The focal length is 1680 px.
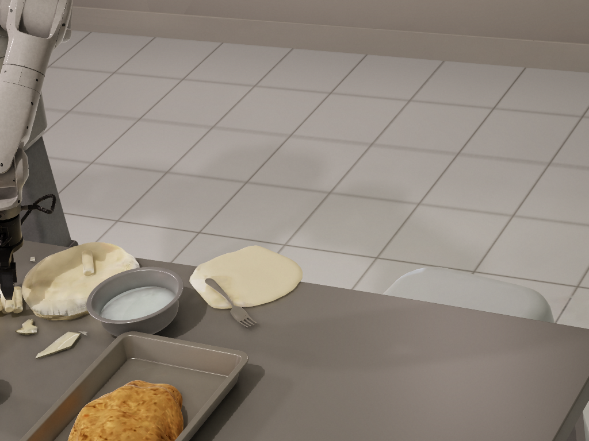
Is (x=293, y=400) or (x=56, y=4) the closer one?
(x=293, y=400)

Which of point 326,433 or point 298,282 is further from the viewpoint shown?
point 298,282

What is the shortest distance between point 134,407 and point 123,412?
0.03m

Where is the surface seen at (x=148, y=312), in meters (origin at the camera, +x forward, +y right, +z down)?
(3.171, -0.277, 0.175)

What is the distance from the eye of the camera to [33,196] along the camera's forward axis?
3807 mm

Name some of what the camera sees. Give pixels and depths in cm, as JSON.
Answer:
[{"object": "pale scrap", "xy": [62, 341], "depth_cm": 318.2}, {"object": "metal utensil", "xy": [238, 316], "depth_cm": 316.1}, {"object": "pale roll", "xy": [86, 269], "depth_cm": 330.3}]

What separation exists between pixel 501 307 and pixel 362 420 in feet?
2.09

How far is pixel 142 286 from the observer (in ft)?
10.67

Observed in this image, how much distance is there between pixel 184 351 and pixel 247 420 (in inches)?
8.65

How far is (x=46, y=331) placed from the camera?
323.2cm

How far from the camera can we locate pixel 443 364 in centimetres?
293.3

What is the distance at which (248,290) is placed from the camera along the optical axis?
10.577 feet

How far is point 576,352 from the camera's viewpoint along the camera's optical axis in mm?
2901

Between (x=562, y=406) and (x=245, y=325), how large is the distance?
2.117 feet

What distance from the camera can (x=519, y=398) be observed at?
2.82m

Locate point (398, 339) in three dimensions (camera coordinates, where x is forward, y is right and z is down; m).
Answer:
(3.019, 0.187, 0.215)

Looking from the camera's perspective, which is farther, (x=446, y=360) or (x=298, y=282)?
(x=298, y=282)

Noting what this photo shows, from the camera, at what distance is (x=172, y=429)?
2.88m
